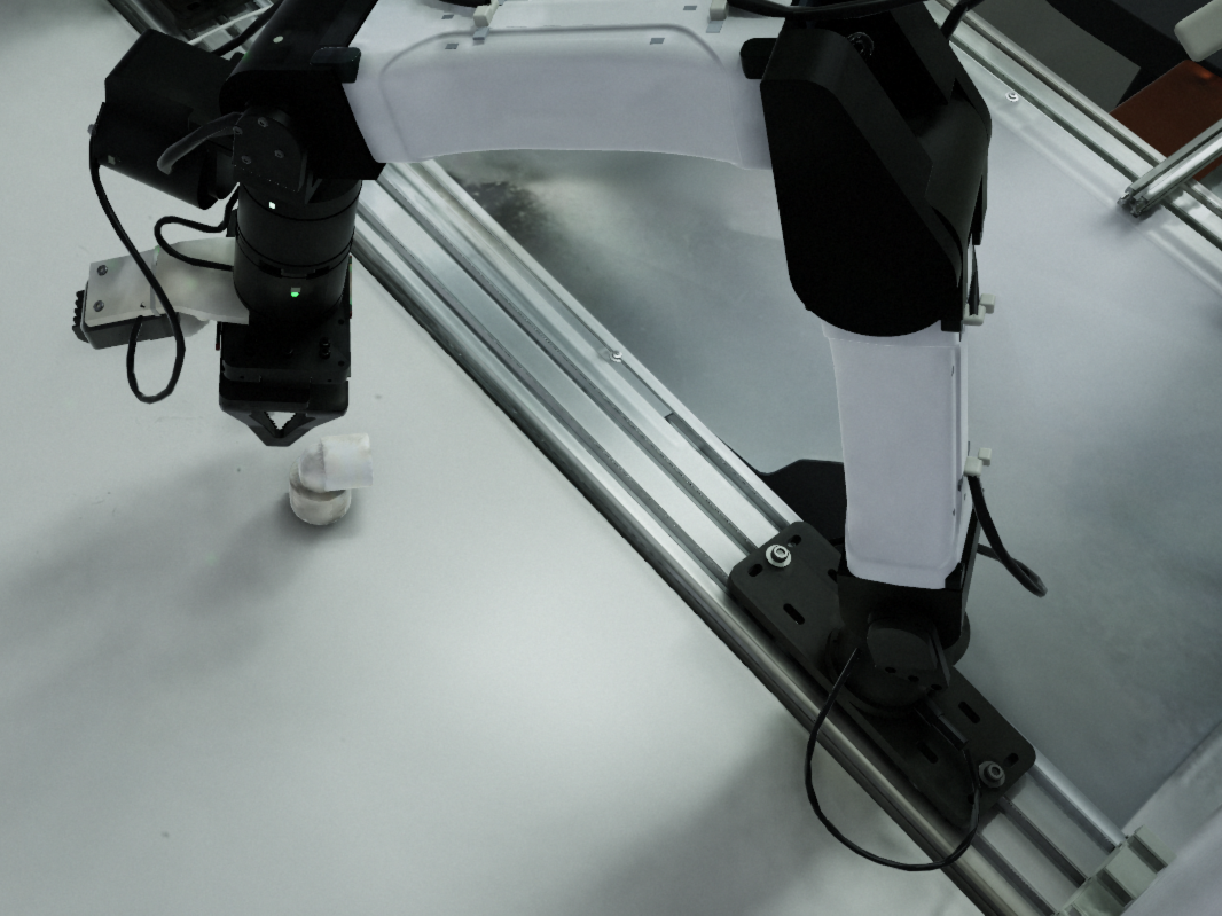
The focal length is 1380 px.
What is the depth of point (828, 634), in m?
0.831
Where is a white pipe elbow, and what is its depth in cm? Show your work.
Pixel: (326, 464)
Opposite edges: (288, 483), (373, 476)
Span in pixels = sqrt((373 - 288)^2 + (483 - 476)^2) = 85 px
Real span: about 5.4 cm
Distance = focal length * real span / span in pixels = 1380 * 5.4 / 85 = 87.7 cm
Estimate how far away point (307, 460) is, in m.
0.828
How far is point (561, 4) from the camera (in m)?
0.534
